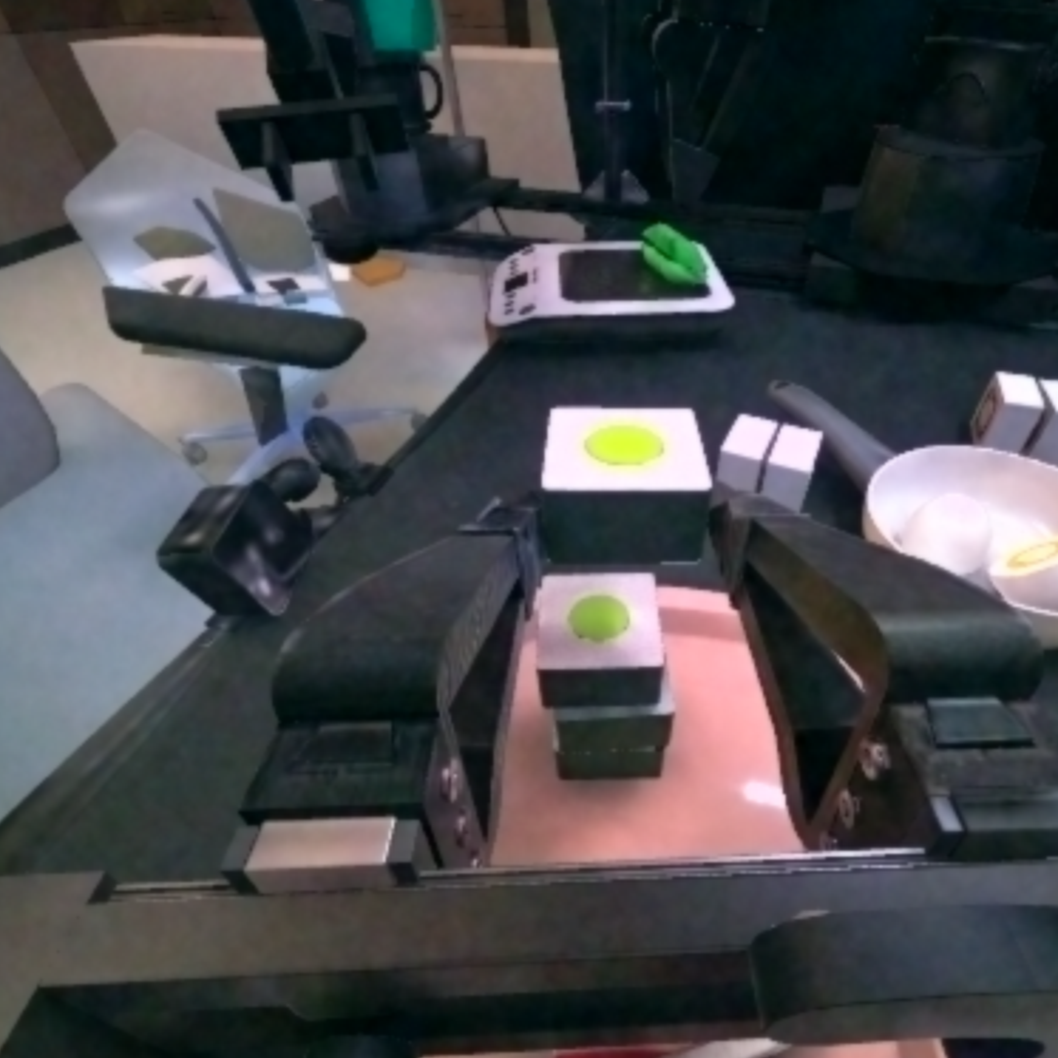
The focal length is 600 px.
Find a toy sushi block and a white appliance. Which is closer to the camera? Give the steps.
Toy sushi block: at (599, 639), depth ~ 17.6 cm
White appliance: at (597, 299), depth ~ 44.0 cm
Depths: 17.6 < 44.0
Closer to the camera: toy sushi block
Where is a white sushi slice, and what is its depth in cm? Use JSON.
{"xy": [1005, 418], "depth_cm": 33.9}
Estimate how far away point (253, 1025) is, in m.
0.07
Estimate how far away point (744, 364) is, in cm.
44.0
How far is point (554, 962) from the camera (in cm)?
5.6
